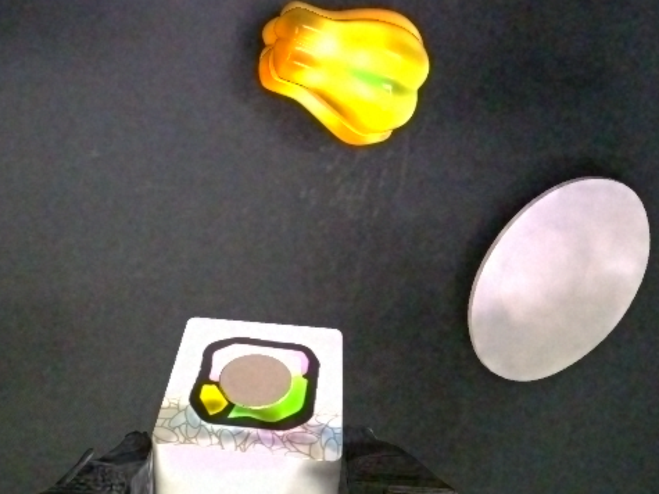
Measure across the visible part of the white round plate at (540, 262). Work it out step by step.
Physical span ≈ 12.1 cm
Edge pixels: (478, 357), (638, 198)
Span in the image = sqrt((638 - 478)^2 + (357 - 198)^2) = 226 px
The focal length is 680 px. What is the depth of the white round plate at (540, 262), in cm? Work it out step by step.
Distance from the camera = focal length * physical span / span in the image = 680 * 12.1 / 226 = 36.4 cm
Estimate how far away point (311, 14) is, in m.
0.239
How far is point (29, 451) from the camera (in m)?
0.293
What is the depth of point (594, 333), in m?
0.394
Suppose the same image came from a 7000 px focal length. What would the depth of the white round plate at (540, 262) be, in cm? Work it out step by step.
Distance from the camera = focal length * physical span / span in the image = 7000 * 12.1 / 226 = 374.8 cm
